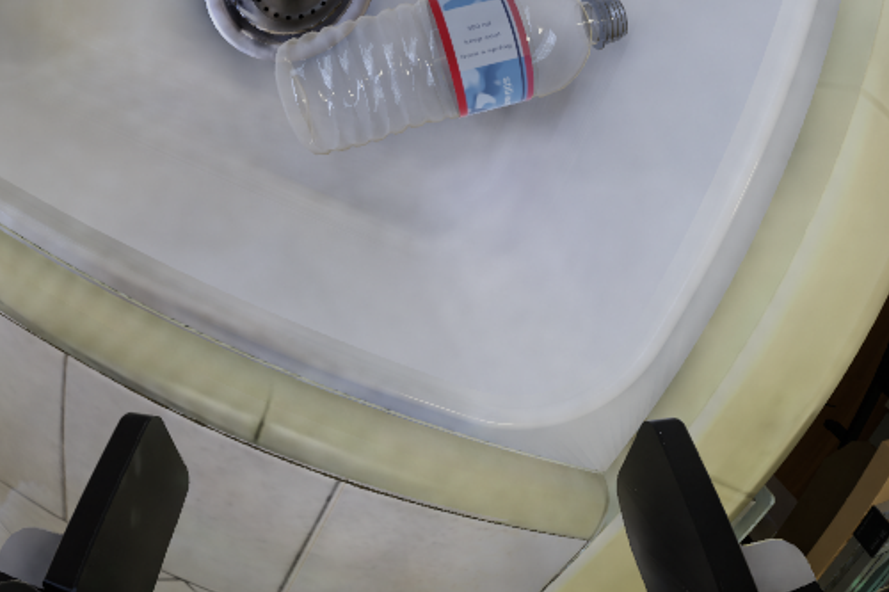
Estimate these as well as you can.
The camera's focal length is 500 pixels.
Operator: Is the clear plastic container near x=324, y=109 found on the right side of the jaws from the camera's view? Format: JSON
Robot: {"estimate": false}
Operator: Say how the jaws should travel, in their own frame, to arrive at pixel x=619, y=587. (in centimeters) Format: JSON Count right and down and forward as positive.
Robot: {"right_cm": 9.5, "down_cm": 15.3, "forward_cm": 1.2}
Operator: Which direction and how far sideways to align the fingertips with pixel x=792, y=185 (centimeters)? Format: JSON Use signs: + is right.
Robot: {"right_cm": 13.8}
